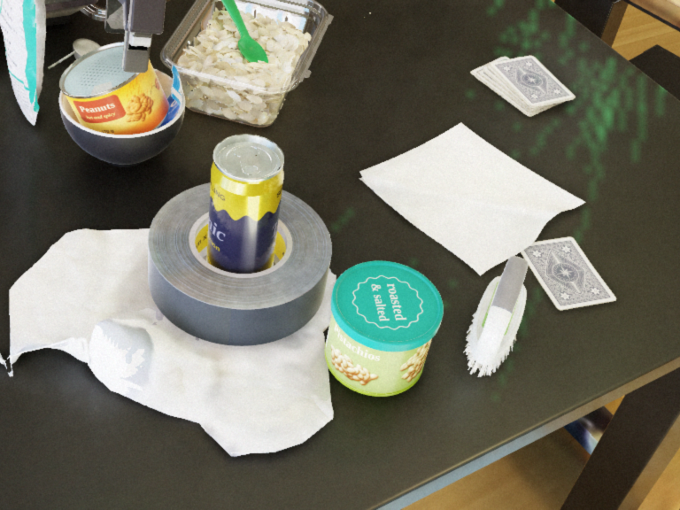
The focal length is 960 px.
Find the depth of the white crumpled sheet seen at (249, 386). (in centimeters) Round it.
76 centimeters

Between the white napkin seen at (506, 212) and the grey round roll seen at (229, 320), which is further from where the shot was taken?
the white napkin

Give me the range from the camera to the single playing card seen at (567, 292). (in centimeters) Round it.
89 centimeters

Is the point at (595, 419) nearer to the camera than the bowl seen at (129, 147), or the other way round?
the bowl seen at (129, 147)

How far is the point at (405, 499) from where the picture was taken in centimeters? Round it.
72 centimeters

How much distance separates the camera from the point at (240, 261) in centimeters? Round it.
78 centimeters

